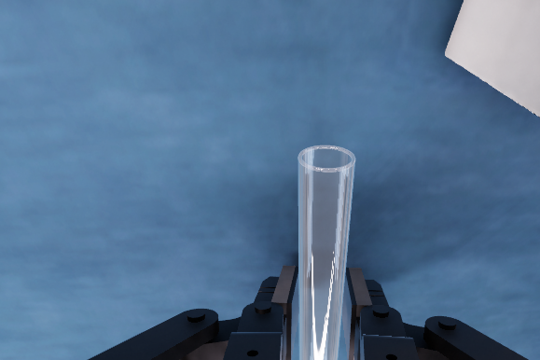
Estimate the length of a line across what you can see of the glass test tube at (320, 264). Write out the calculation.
True span: about 1.8 cm
Endpoints: (298, 264), (346, 264)
Span in the image = 346 - 298 = 48 px
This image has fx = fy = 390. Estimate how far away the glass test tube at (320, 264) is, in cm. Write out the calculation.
Distance from the camera = focal length * true span / span in the image = 390 * 1.8 / 48 = 14.6 cm
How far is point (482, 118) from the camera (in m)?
0.132
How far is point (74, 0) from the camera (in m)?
0.107
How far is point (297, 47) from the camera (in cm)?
11.6
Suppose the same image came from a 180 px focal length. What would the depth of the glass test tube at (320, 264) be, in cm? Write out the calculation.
Distance from the camera = focal length * true span / span in the image = 180 * 1.8 / 48 = 6.8 cm
